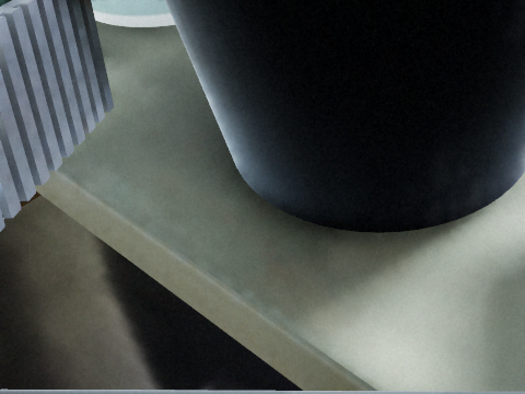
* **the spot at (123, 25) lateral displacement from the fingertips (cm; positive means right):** -6
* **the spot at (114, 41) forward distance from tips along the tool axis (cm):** 5
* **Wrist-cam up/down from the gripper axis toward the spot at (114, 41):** down
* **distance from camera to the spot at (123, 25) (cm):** 18
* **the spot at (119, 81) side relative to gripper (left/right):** left
